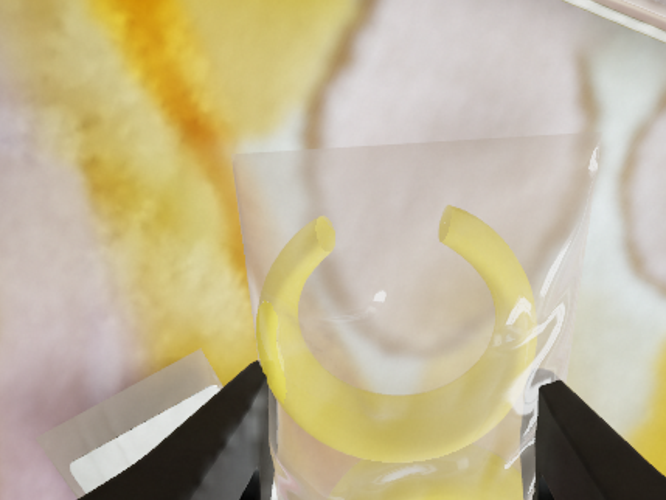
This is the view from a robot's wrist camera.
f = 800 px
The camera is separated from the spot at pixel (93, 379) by 20.6 cm.
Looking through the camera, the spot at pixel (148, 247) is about 19.3 cm away.
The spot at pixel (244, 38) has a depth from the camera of 17.2 cm.
